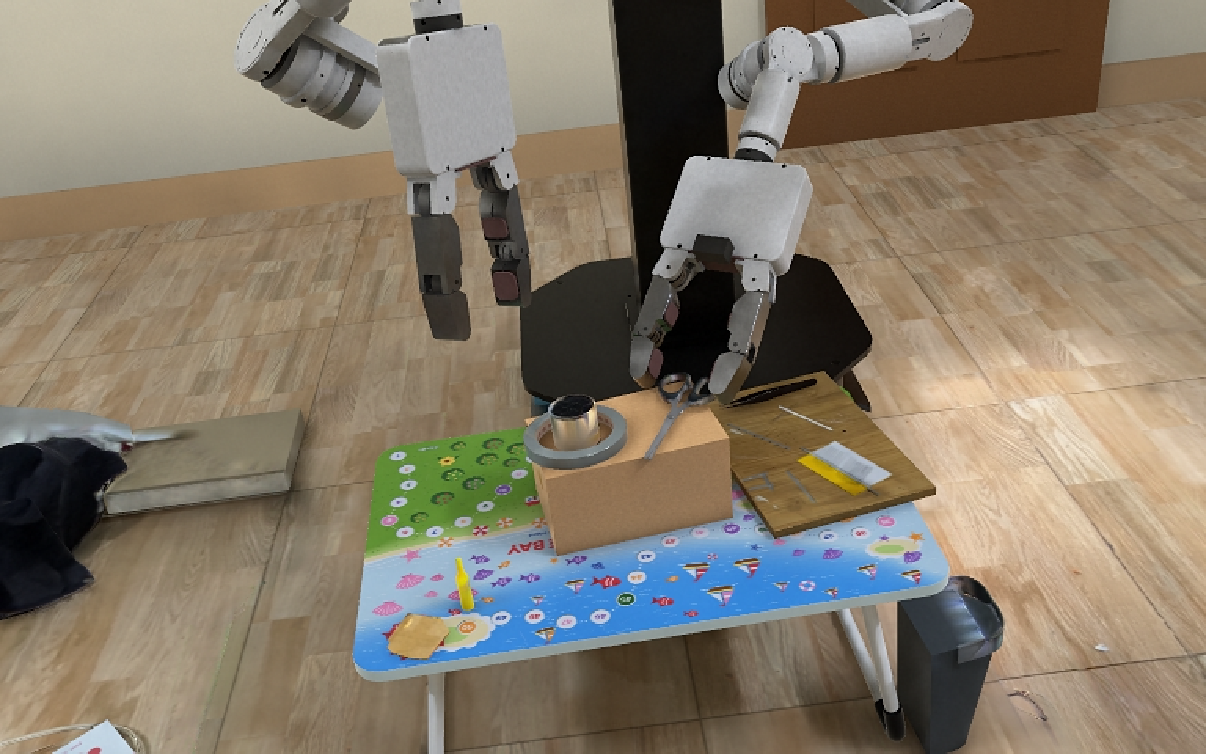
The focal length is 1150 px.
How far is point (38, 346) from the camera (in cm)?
253.0
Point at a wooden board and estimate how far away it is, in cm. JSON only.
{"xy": [785, 500], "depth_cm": 128.7}
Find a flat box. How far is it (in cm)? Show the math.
Location: (197, 475)
Edge pixels: (127, 471), (299, 448)
Size in pixels = sqrt((299 - 127)^2 + (471 - 448)^2) = 174 px
Real size ≈ 29.1 cm
Depth = focal length * real size / size in pixels = 1150 * 29.1 / 174 = 192.3 cm
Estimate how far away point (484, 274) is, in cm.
262.4
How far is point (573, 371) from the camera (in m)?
1.69
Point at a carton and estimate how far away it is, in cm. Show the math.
Location: (594, 517)
Edge pixels: (535, 487), (728, 445)
Size in pixels = sqrt((728 - 535)^2 + (487 - 445)^2) = 198 px
Real size ≈ 22.3 cm
Depth = focal length * real size / size in pixels = 1150 * 22.3 / 198 = 129.5 cm
